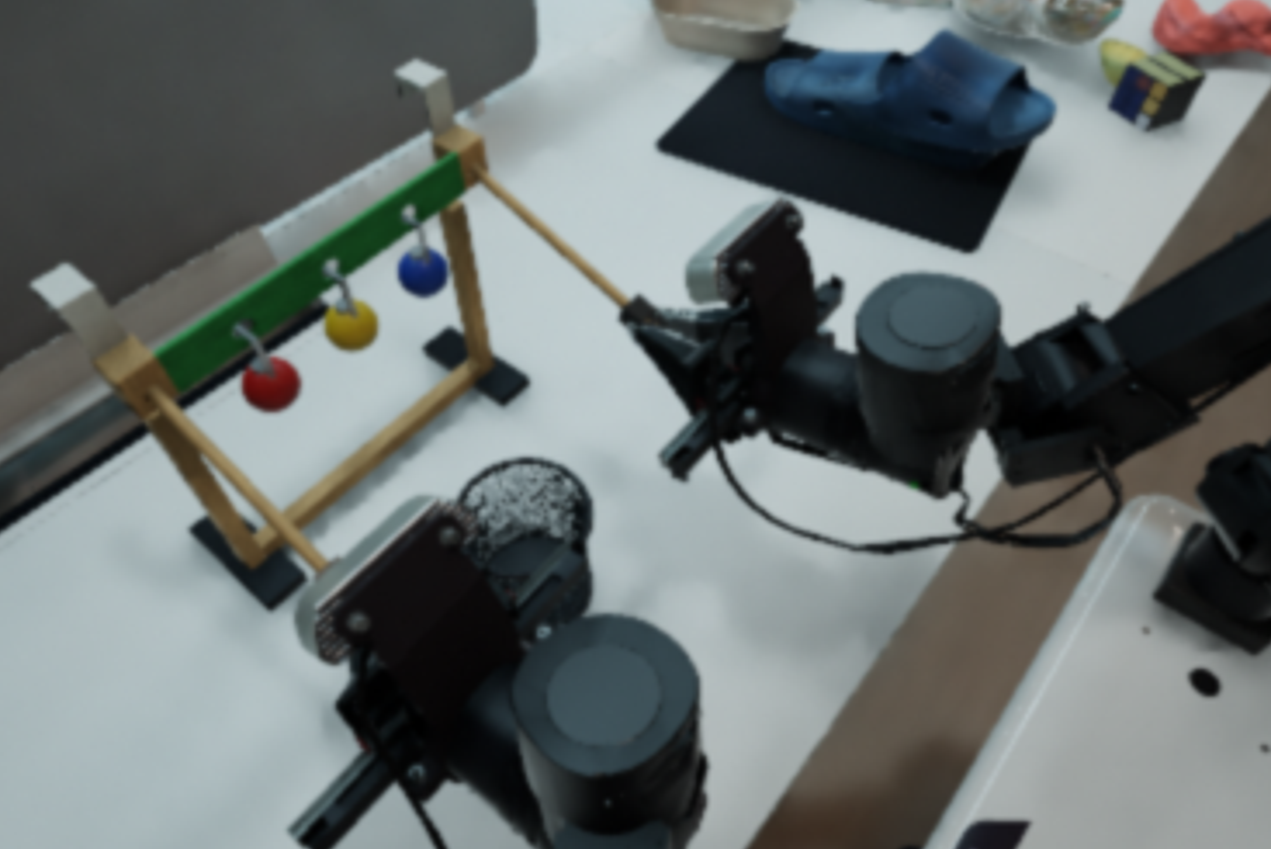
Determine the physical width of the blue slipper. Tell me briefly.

Roughly 4.5 inches.

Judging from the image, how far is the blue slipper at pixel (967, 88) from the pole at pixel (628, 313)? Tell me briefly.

It comes to 21.4 inches.

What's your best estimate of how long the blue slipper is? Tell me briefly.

Probably 10.5 inches.

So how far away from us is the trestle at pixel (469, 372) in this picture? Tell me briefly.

Estimated at 28.9 inches.

